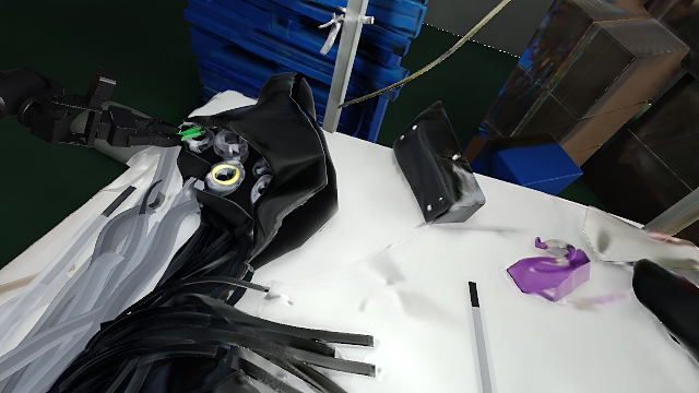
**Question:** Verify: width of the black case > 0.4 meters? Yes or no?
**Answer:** No

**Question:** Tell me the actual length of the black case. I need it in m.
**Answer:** 0.305 meters

